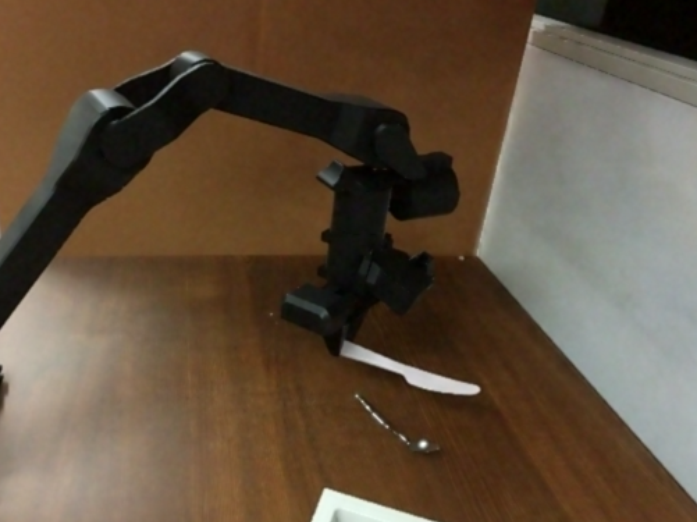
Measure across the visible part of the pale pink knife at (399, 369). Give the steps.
Physical span ≈ 14.8 cm
Opposite edges: (341, 349), (469, 393)
Apparent span = √((469 - 341)² + (393 - 349)²) = 135 px
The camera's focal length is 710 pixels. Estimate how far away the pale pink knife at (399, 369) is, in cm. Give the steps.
Depth = focal length × physical span / apparent span = 710 × 14.8 / 135 = 77.8 cm
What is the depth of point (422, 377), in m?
0.750
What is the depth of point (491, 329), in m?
1.024
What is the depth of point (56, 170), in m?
0.573
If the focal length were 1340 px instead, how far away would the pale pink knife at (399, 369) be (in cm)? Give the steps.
Depth = focal length × physical span / apparent span = 1340 × 14.8 / 135 = 146.9 cm
